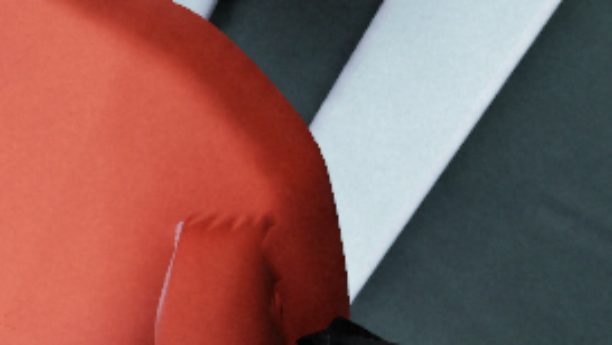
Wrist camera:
- How far back from the lens is point (261, 81)?
- 140 mm
- closest to cam between point (243, 209) and point (436, 256)?
- point (243, 209)
- For this image, determine the depth of point (400, 202).
- 246 mm
- how much further is point (366, 213) than point (184, 61) from the cam
- 114 mm
- need distance point (366, 213) to point (184, 61)
- 117 mm
- Judging from the image, how far is point (543, 305) from point (243, 209)?
- 125 mm
